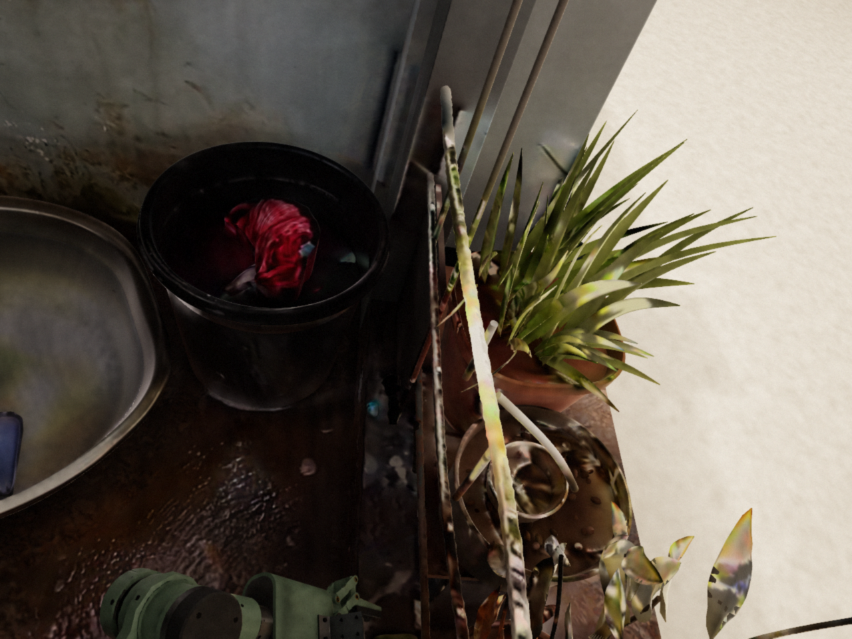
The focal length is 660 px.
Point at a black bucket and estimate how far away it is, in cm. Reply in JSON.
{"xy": [350, 249], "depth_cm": 109.0}
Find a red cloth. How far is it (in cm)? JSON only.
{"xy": [282, 269], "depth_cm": 94.6}
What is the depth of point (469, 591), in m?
0.814
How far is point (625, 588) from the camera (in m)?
0.503
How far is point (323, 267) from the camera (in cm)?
105.1
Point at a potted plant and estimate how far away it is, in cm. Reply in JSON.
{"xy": [639, 580], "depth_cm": 45.4}
